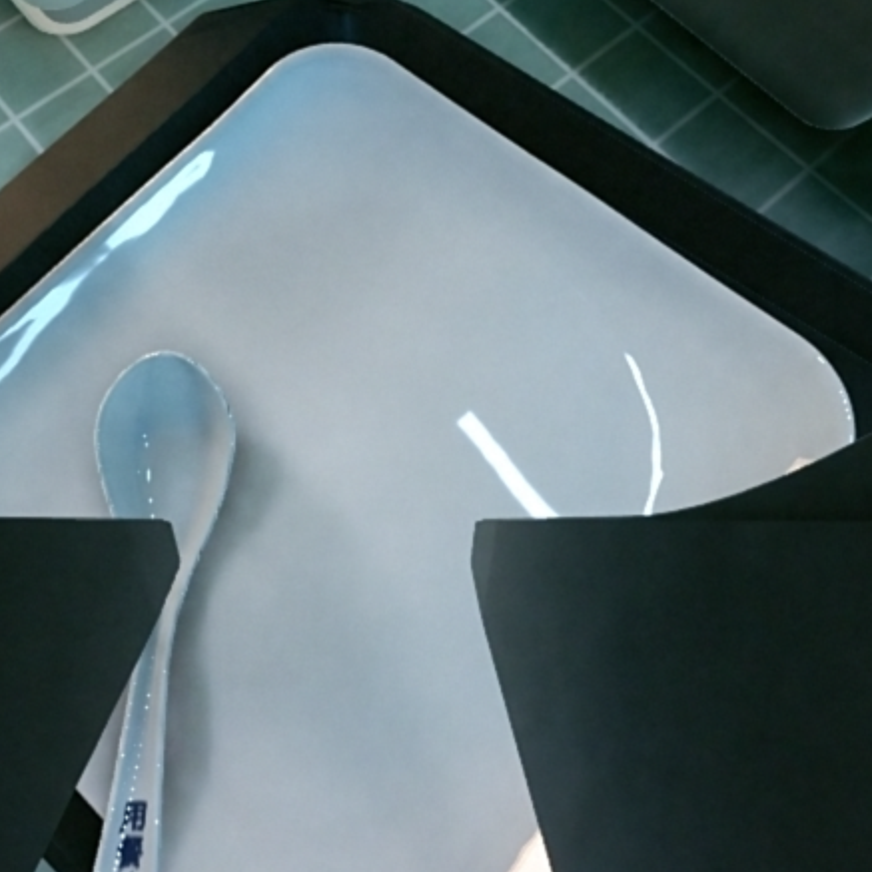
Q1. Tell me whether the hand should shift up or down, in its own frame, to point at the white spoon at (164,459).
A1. Down

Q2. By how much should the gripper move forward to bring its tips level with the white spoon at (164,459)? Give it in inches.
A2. 2.6 inches

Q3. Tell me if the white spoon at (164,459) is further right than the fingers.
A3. No

